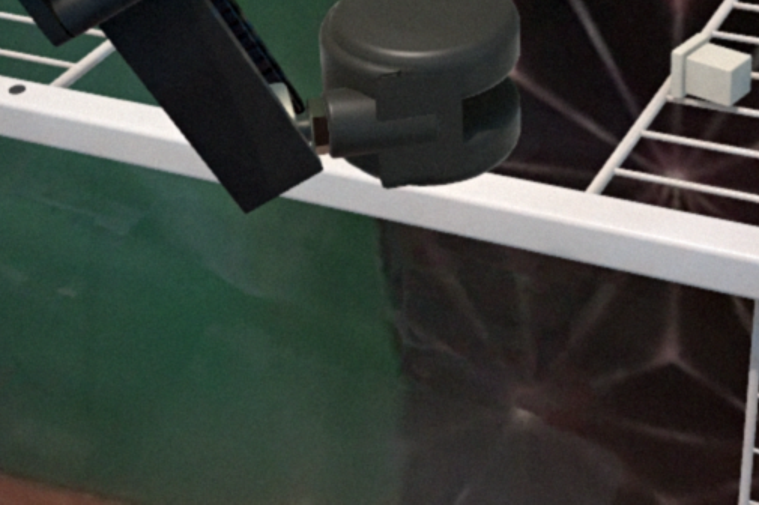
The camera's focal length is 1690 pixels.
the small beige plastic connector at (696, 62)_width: 29 mm.
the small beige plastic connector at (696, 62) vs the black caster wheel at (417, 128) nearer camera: The black caster wheel.
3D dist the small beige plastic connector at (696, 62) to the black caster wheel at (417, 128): 206 mm.
